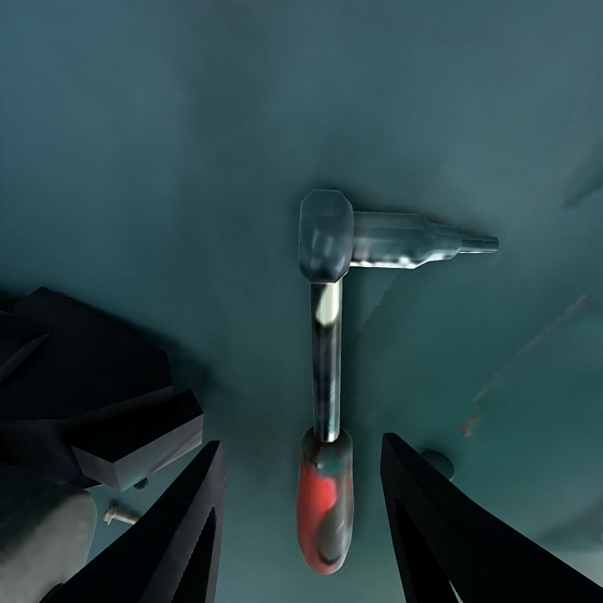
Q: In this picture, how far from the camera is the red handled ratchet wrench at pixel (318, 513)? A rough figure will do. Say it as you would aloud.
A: eighteen centimetres
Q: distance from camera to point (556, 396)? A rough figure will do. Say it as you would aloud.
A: sixteen centimetres
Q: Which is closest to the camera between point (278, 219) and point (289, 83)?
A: point (289, 83)
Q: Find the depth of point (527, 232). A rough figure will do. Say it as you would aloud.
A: thirteen centimetres
